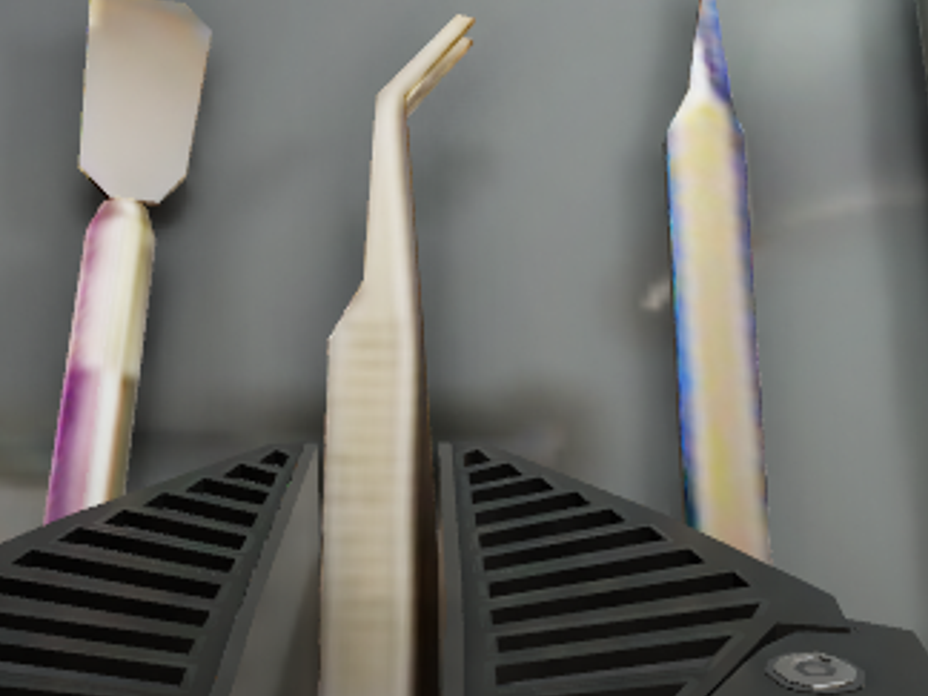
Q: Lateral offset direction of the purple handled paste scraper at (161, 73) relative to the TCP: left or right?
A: left
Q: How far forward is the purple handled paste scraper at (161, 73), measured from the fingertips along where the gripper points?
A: 4.8 centimetres
